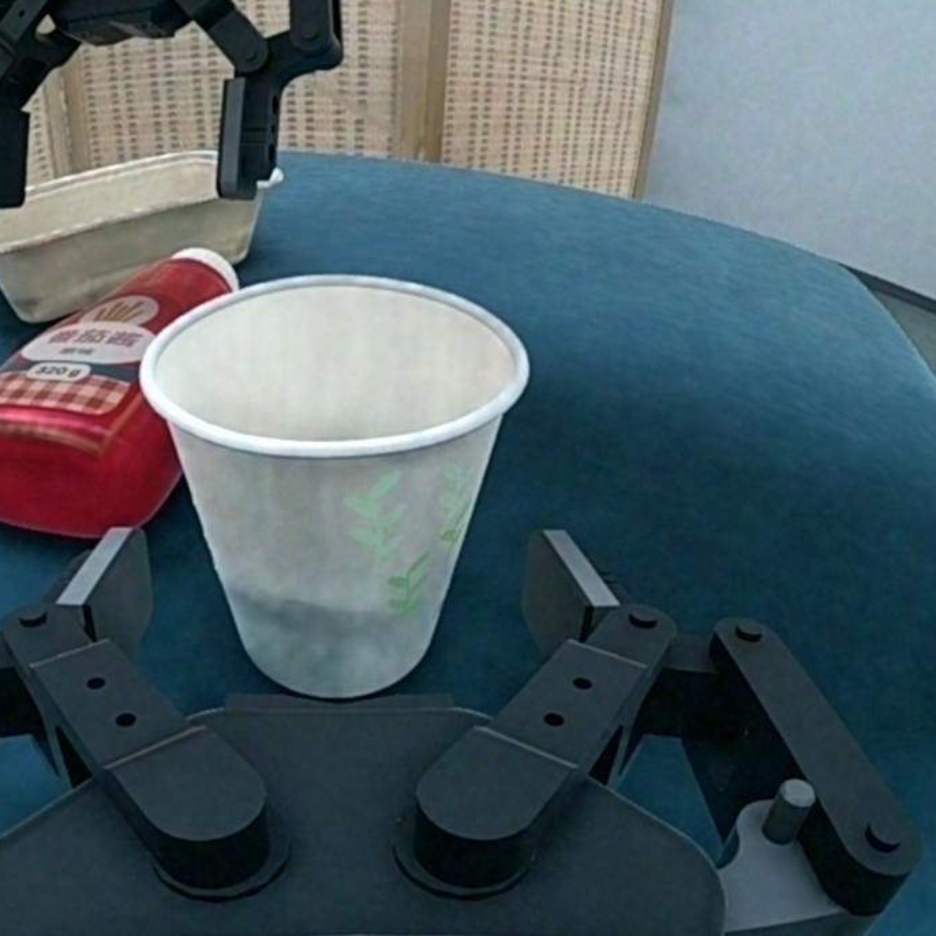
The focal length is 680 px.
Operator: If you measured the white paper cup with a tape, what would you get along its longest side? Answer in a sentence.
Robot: Judging from the image, the white paper cup is about 8.9 centimeters long.
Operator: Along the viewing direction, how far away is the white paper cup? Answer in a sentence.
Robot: The distance between the camera and the white paper cup comes out to 11.9 centimeters.
